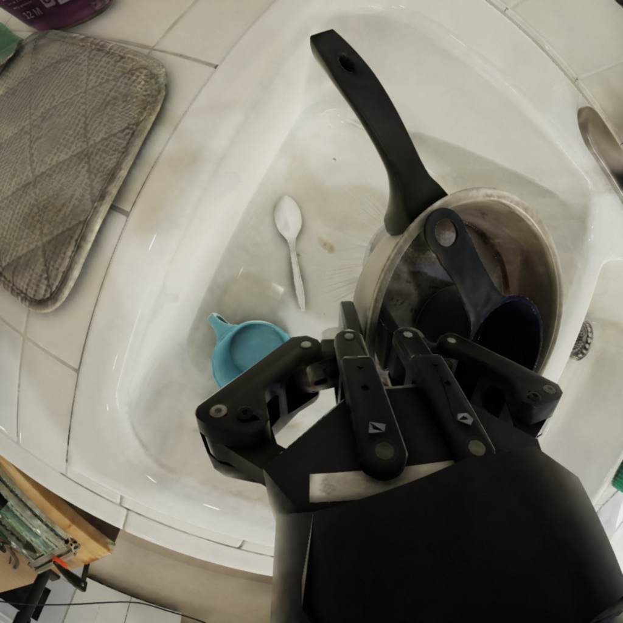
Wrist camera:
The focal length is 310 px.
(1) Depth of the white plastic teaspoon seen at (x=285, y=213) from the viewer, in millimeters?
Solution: About 354 mm from the camera.
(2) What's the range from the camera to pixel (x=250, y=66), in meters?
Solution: Estimated at 0.149 m.
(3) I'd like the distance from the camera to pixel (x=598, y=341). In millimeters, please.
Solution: About 477 mm from the camera.
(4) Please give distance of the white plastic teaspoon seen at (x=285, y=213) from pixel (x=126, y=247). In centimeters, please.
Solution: Close to 22.5 cm.
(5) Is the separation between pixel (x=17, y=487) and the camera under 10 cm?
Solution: No
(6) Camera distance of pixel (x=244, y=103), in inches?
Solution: About 6.3 in from the camera.
